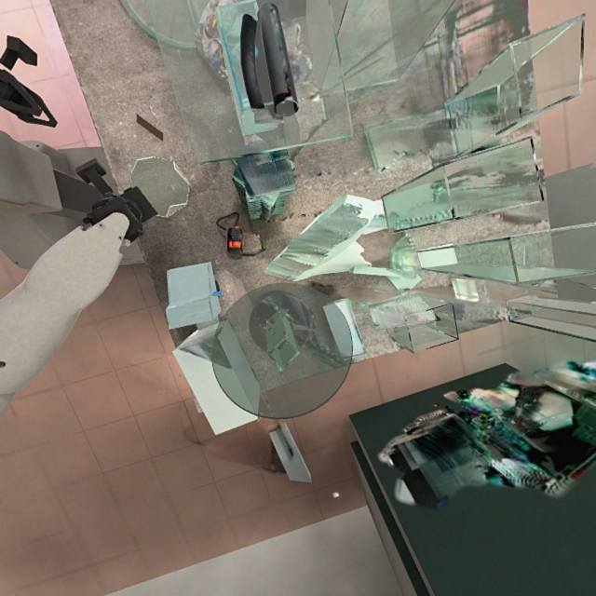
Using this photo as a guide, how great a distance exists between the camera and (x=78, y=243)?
400mm

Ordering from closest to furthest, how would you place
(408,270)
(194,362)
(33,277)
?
1. (33,277)
2. (194,362)
3. (408,270)

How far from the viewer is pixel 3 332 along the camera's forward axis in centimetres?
37.5

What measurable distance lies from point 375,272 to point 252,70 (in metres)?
0.534

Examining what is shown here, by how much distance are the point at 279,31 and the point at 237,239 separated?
15.61 inches

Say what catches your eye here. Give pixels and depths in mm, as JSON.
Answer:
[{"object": "glass box", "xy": [465, 196], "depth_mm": 700}, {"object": "round glass stand", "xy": [310, 359], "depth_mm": 526}]

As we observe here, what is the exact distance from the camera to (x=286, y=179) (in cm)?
49.7

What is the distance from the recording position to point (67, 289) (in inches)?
16.01

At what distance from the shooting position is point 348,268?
724 mm

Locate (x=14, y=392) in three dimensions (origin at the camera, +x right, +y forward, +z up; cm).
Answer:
(-45.4, 41.3, -15.1)

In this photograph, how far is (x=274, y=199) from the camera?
1.653 ft

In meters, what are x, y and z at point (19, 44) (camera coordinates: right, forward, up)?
(-0.565, 0.523, 0.514)

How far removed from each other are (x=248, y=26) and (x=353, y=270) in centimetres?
52.1

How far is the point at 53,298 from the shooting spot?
401 millimetres

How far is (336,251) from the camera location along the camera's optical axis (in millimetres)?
509

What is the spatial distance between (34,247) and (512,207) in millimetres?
1528

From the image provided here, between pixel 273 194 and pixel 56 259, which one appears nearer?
pixel 56 259

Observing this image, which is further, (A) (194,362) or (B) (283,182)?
(A) (194,362)
